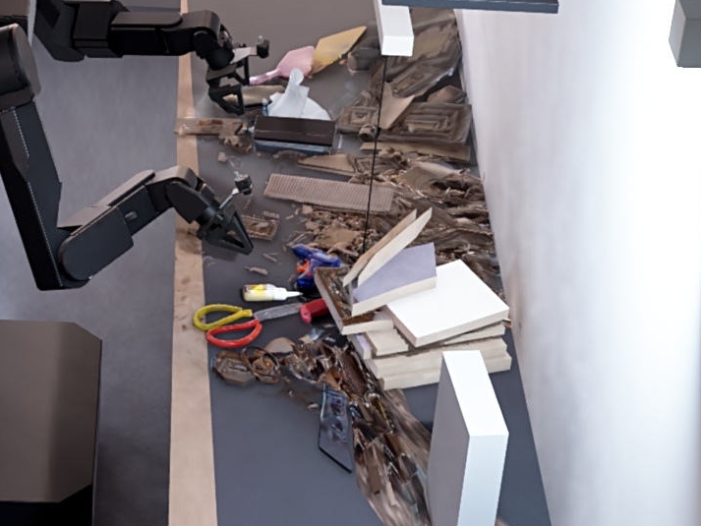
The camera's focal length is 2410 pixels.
**Do you think the scraps at pixel [386, 487] or the large brown corrugated sheet at pixel [348, 199] is closer to the camera?**
The scraps.

**Do you think the point at [462, 13] or the point at [583, 458] is closer to the camera?**
The point at [583, 458].

**Do you think the point at [201, 143] or the white box at pixel [471, 507] is closer to the camera?**
The white box at pixel [471, 507].

